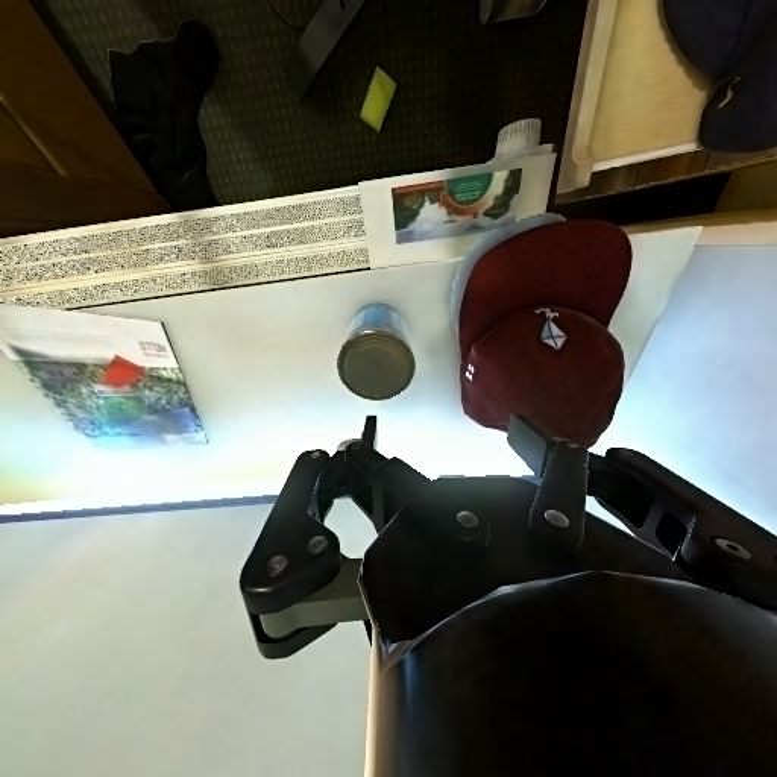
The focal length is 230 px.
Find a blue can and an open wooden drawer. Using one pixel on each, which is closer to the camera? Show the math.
Blue can: at (378, 334), depth ≈ 20.3 cm
Open wooden drawer: at (645, 64), depth ≈ 25.2 cm
Comparison: 20.3 < 25.2
Closer: blue can
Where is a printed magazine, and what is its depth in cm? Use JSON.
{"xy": [138, 374], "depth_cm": 34.1}
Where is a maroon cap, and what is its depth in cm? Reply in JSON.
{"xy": [548, 364], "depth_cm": 23.4}
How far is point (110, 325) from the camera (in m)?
0.303
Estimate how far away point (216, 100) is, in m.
0.719
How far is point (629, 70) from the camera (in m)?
0.254
